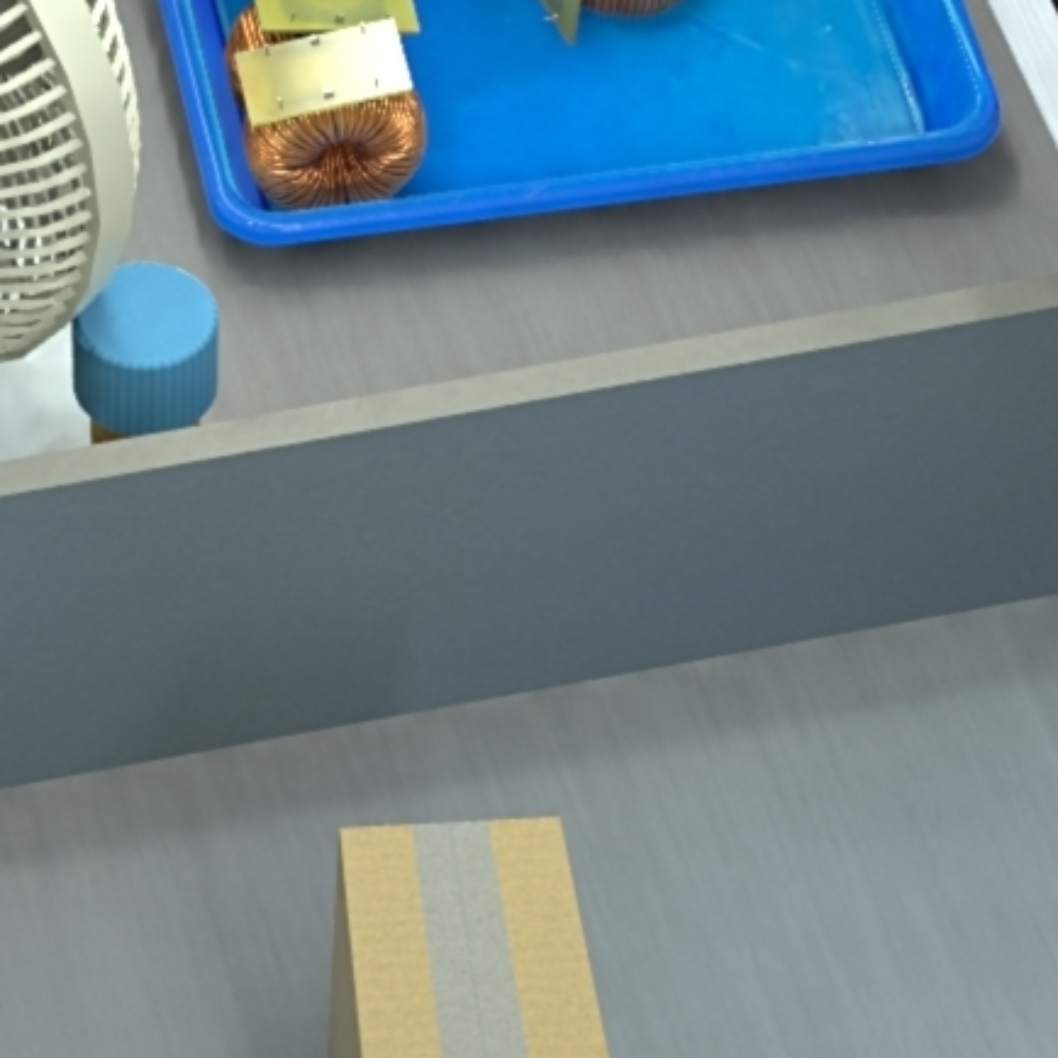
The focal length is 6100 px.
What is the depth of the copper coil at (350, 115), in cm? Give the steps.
Actual span: about 5.5 cm
Edge pixels: (244, 140), (418, 100)
Apparent span = sqrt((418 - 244)^2 + (140 - 100)^2) = 179 px
Distance = focal length * actual span / apparent span = 6100 * 5.5 / 179 = 187.4 cm
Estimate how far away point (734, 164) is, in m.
1.880
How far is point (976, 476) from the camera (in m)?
1.750
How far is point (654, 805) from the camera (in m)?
1.752
